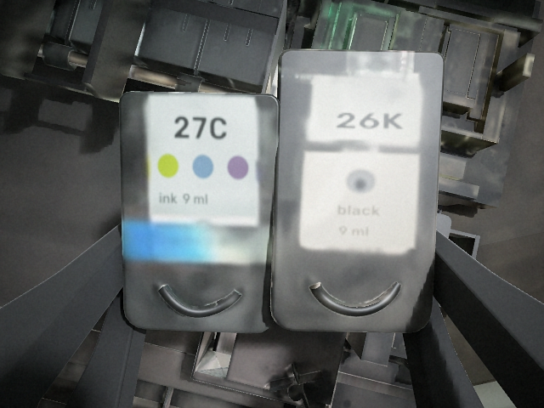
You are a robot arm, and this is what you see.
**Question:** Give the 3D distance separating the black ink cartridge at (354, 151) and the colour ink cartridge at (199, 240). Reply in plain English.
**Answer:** Roughly 0.036 m.

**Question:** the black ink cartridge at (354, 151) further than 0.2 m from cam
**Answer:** No

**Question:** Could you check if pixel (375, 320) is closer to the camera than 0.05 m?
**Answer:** No

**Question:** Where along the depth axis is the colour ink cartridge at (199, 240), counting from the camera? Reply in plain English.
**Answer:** Approximately 0.086 m.

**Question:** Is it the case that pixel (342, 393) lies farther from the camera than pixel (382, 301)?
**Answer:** Yes

